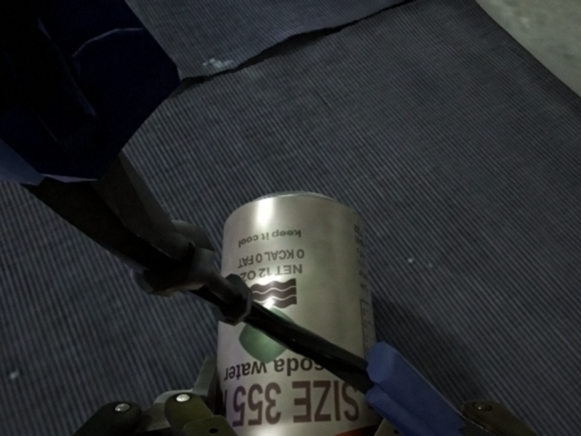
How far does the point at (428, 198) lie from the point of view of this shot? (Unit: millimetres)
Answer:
approximately 286 mm
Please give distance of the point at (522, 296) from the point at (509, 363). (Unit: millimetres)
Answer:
approximately 39 mm
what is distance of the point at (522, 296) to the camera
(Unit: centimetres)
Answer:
approximately 25.6 cm
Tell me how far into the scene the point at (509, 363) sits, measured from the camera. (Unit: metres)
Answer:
approximately 0.238 m
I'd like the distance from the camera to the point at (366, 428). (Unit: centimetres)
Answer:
approximately 15.6 cm
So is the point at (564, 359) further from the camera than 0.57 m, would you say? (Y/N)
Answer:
N
